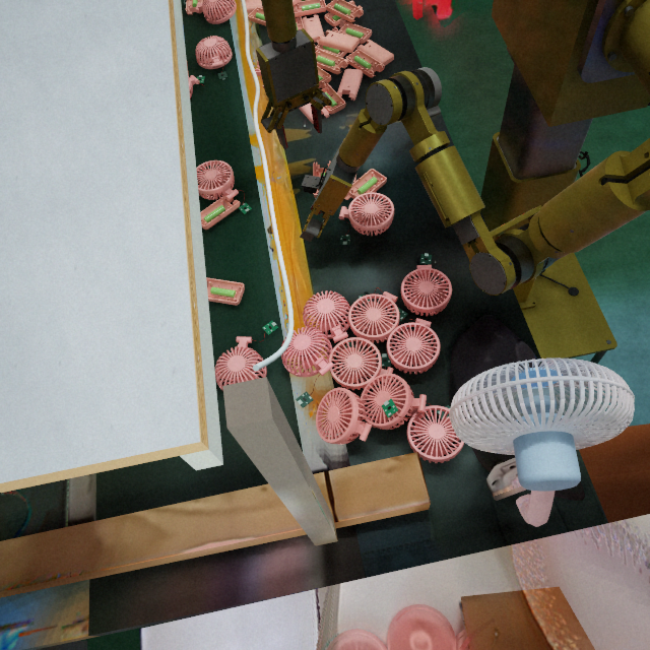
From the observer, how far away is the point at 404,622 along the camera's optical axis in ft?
2.641

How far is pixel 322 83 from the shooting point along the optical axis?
55.84 inches

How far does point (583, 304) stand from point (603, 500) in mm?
544

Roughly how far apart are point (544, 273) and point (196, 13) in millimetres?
1218

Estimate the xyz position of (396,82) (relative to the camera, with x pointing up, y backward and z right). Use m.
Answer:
(0.353, -0.853, 0.104)

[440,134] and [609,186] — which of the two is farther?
[440,134]

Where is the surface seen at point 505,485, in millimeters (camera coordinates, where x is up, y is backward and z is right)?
(-237, -862, 266)

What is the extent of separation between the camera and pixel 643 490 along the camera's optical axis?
1615mm

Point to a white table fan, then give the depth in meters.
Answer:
(551, 413), 0.659 meters

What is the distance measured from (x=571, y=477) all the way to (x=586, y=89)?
0.575m

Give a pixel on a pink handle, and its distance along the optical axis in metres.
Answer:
(222,210), 1.251 metres

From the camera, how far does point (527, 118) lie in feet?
3.441

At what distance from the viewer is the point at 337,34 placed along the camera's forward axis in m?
1.474

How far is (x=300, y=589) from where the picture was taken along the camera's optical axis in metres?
0.888

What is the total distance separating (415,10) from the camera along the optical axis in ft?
8.683

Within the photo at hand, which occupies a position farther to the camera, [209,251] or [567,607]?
[209,251]

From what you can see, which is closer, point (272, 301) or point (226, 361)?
point (226, 361)

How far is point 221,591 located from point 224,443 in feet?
0.771

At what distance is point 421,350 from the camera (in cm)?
102.0
